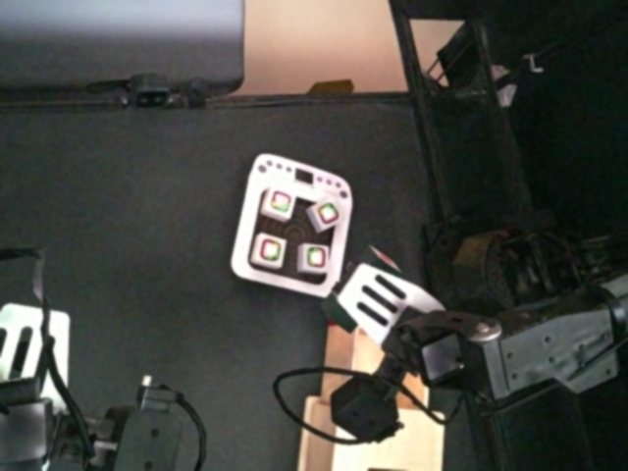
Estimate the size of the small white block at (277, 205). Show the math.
Actual size: about 4.1 cm
Opposite edges: (273, 218), (283, 188)
Size in the image = sqrt((283 - 273)^2 + (218 - 188)^2) = 32 px
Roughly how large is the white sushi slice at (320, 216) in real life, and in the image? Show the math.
Actual size: about 4.1 cm
Opposite edges: (311, 221), (337, 208)
Size in the image = sqrt((337 - 311)^2 + (221 - 208)^2) = 29 px
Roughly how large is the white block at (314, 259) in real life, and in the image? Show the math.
Actual size: about 4.2 cm
Opposite edges: (297, 259), (328, 259)
Size in the image = 328 - 297 = 31 px
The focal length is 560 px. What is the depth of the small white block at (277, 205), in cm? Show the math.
Distance from the camera = focal length * actual size / size in the image = 560 * 4.1 / 32 = 71.8 cm
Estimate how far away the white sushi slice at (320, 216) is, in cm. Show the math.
Distance from the camera = focal length * actual size / size in the image = 560 * 4.1 / 29 = 79.2 cm
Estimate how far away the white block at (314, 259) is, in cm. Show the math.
Distance from the camera = focal length * actual size / size in the image = 560 * 4.2 / 31 = 75.9 cm
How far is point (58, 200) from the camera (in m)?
0.69
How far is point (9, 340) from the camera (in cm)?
37.0
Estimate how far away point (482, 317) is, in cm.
42.3
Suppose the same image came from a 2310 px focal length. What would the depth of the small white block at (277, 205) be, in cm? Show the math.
Distance from the camera = focal length * actual size / size in the image = 2310 * 4.1 / 32 = 296.0 cm
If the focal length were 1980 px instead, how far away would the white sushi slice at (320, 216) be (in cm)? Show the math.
Distance from the camera = focal length * actual size / size in the image = 1980 * 4.1 / 29 = 279.9 cm
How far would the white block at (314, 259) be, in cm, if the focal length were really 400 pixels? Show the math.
Distance from the camera = focal length * actual size / size in the image = 400 * 4.2 / 31 = 54.2 cm
